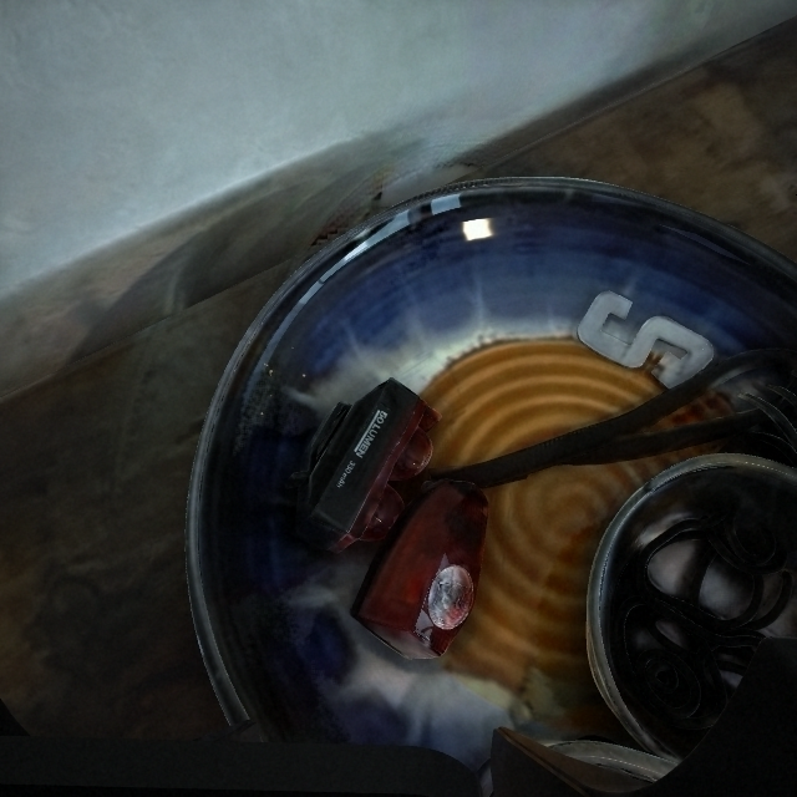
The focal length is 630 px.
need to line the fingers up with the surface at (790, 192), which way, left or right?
right
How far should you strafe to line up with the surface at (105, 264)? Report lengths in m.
left: 0.120 metres
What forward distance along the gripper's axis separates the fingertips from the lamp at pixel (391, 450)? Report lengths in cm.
9.2 centimetres
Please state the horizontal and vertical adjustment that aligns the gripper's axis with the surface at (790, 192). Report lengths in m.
right: 0.224 metres; up: 0.106 metres
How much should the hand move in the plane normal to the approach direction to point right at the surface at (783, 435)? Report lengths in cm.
right: 15.4 centimetres; up: 2.5 centimetres
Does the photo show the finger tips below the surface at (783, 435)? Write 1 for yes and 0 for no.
1
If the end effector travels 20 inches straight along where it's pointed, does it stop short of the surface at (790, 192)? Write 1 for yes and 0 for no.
0
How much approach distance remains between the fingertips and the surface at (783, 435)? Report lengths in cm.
11.5 centimetres
